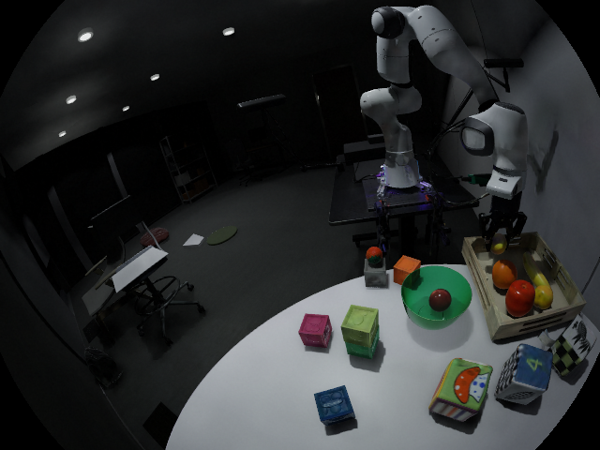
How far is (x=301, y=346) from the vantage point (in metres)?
0.45

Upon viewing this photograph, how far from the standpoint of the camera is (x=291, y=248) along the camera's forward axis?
2.20m

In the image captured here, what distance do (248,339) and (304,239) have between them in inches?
71.46

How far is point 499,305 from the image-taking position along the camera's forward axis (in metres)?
0.35

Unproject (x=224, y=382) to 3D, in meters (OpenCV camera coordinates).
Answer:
(-0.167, 0.347, 0.393)

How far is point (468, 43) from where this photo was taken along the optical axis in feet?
3.41

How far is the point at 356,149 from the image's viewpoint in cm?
139.1

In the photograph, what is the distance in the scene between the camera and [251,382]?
38.4cm

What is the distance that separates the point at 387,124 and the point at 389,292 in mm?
580

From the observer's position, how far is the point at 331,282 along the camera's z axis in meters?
1.64

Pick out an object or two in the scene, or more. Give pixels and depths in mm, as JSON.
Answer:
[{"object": "white slab", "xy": [146, 260], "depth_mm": 1443}, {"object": "red tomato", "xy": [526, 292], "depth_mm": 274}, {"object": "orange fruit", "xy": [502, 268], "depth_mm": 362}, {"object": "green bowl", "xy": [416, 280], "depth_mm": 451}, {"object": "light green block", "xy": [355, 329], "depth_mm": 339}, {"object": "patterned block", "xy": [518, 354], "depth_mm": 192}]

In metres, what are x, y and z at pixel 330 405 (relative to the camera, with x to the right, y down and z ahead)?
(0.048, 0.287, 0.274)

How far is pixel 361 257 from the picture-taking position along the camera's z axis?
180.5cm

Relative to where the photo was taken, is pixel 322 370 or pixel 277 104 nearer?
pixel 322 370

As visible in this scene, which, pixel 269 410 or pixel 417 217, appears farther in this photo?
pixel 417 217

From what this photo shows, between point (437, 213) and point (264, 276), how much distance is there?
152.3 centimetres

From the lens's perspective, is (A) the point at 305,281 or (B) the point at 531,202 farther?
(A) the point at 305,281

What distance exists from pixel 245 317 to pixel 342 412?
4.610 feet
